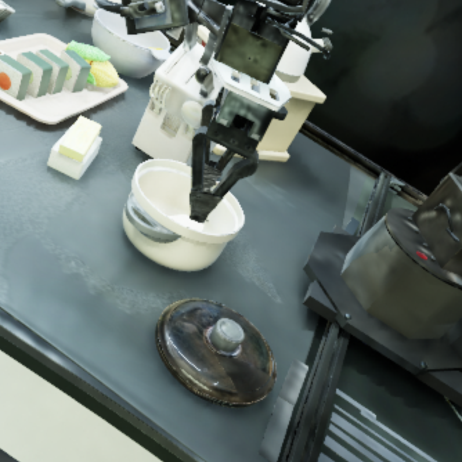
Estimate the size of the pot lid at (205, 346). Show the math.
Real span ≈ 11.1 cm
Opposite edges: (160, 316), (270, 389)
Apparent span = √((270 - 160)² + (389 - 316)²) = 132 px
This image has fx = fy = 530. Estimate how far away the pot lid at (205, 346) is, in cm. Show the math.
Depth = focal length · real span / apparent span = 530 · 11.1 / 132 = 44.6 cm
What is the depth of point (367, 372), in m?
0.538
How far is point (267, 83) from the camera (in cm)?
40.3
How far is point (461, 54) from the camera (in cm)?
81.9
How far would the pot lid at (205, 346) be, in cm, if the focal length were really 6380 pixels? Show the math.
Depth = focal length · real span / apparent span = 6380 · 11.1 / 132 = 536.5 cm
